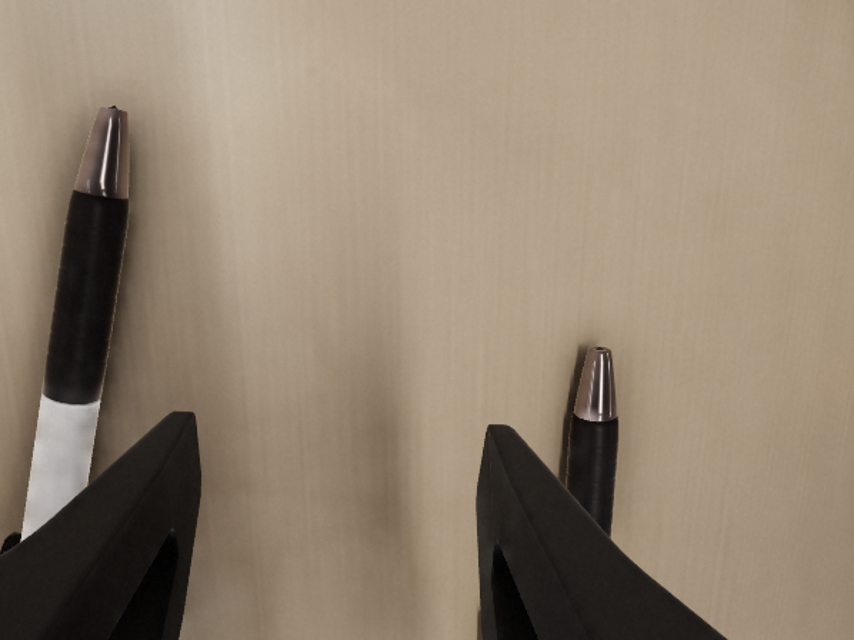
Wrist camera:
How far should you strafe to line up with the white writing utensil at <92, 222> in cm? left by 4.5
Where does the spot at <174, 136> sit, left or right, with respect to the gripper? left
Lateral offset direction of the spot at <44, 236> relative to the TCP: left or right? left
At what distance from the camera does the white writing utensil at <92, 222> appear in cm? Digits only. 14.9
if the hand moves 4.4 cm straight ahead, does it still fall short of the spot at <44, 236> Yes.
